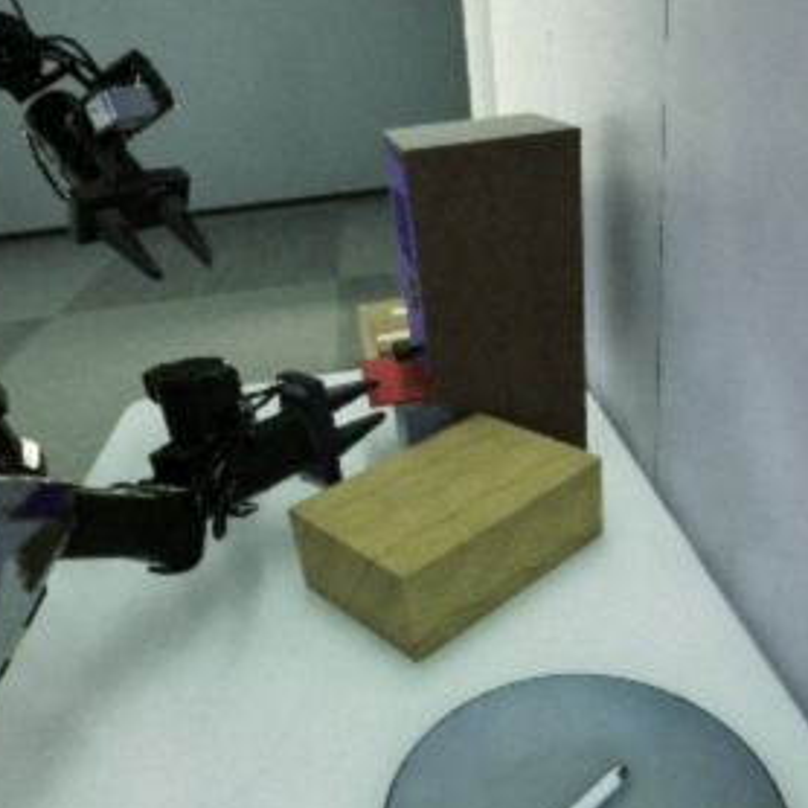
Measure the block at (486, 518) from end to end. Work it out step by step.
Real size ≈ 25.5 cm
Opposite edges: (325, 598), (601, 462)
Size in the image = √((601 - 325)² + (598 - 462)²) = 308 px
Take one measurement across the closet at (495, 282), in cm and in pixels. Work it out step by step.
Real size ≈ 17.0 cm
Opposite edges: (404, 286), (584, 280)
Size in the image = √((584 - 404)² + (286 - 280)²) = 180 px
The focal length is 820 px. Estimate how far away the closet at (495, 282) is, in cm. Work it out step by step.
Distance from the camera = focal length · real size / size in the image = 820 · 17.0 / 180 = 77.4 cm
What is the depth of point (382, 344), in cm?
232.8
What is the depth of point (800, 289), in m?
0.454
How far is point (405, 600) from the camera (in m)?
0.576
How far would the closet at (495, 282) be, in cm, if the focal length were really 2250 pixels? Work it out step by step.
Distance from the camera = focal length · real size / size in the image = 2250 · 17.0 / 180 = 212.5 cm
